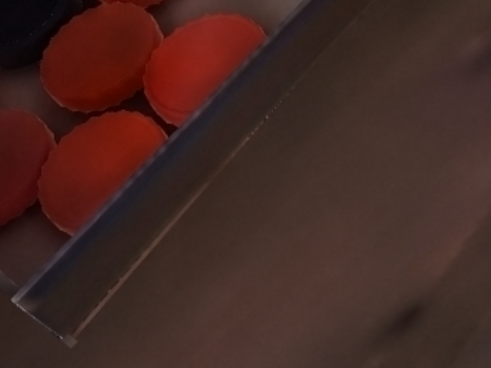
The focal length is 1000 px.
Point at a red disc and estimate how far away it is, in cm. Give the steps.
Position in the image: (118, 46)
Edge pixels: (47, 90), (156, 24)
Apparent span = sqrt((156 - 47)**2 + (90 - 24)**2) = 127 px
Actual span ~ 3.2 cm
Depth = focal length * actual span / apparent span = 1000 * 3.2 / 127 = 25.2 cm
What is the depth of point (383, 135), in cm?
46.2
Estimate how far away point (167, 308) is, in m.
0.437
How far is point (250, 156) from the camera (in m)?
0.476
